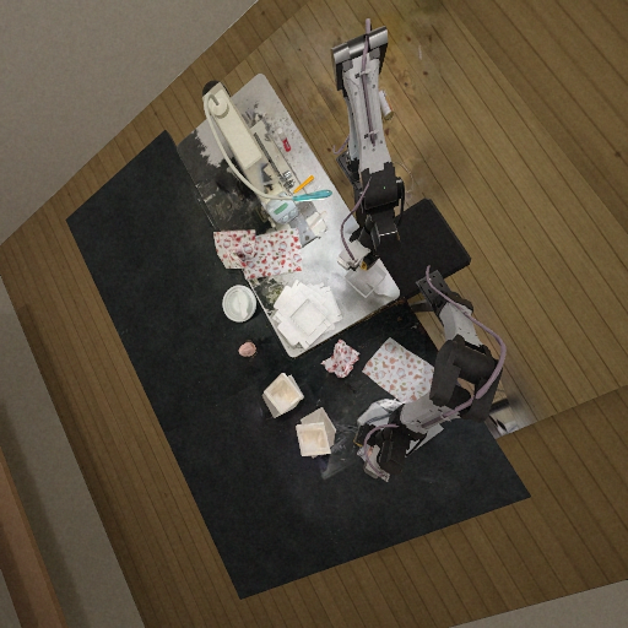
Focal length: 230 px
The white lid at x=237, y=296 or the flat festive tissue sheet at x=415, y=379: which one is farther away from the camera?
(A) the flat festive tissue sheet
(B) the white lid
B
i need the depth for pixel x=427, y=238
(A) 102.3 centimeters
(B) 43.9 centimeters
(C) 67.0 centimeters
(D) 28.7 centimeters
A
Along the optical axis, what's the offset from pixel x=444, y=410 to the sewing machine at x=238, y=136?
(A) 24.4 centimeters
(B) 52.3 centimeters
A
What's the distance from my viewpoint to the flat white cardboard at x=294, y=330?
(A) 89.3 centimeters
(B) 300.4 centimeters
(C) 48.7 centimeters
(D) 163.8 centimeters
A
Quick sanity check: the crumpled festive tissue at x=339, y=364 more than 40 centimeters out from the camera?
(A) Yes
(B) No
A
Which of pixel x=287, y=276 or pixel x=490, y=14 is the shorter distance from the camera?
(A) pixel x=490, y=14
(B) pixel x=287, y=276
B
